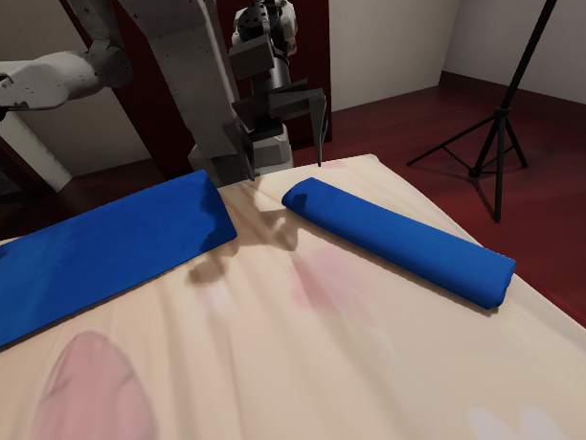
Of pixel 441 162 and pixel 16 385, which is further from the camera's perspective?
pixel 441 162

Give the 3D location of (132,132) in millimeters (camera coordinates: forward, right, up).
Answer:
(1802, -1372, 740)

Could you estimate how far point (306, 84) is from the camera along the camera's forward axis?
285 millimetres

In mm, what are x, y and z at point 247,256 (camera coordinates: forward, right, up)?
(349, -73, -55)

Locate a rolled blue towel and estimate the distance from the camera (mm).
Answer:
[486,280], 258 mm

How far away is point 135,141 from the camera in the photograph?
6.073 feet

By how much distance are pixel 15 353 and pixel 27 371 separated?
0.154 ft

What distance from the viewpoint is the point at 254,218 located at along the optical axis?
1.345 feet

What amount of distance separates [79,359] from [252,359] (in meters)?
0.227

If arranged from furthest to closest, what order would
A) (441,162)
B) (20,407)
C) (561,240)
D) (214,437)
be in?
(441,162) > (561,240) > (20,407) > (214,437)

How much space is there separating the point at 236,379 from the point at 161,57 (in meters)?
0.818

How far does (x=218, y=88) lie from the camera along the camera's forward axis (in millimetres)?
694

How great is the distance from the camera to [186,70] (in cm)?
65.3

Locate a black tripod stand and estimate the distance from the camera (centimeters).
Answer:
[476,171], 113.9 centimeters

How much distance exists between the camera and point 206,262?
13.89 inches

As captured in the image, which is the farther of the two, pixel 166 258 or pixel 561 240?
pixel 561 240

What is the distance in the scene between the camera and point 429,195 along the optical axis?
115.7 cm

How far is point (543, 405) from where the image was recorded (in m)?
0.206

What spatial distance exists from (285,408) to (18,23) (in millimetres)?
2449
